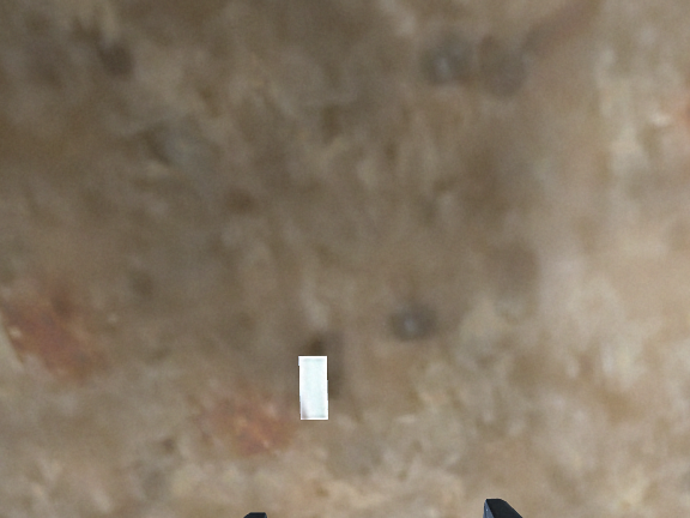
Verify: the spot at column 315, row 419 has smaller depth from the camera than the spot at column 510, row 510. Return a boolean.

False

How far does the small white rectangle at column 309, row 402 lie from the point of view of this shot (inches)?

5.7 in

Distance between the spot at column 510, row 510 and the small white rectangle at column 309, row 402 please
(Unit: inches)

2.2 in

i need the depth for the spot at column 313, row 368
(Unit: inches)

5.6 in

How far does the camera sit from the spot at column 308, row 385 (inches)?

5.7 in

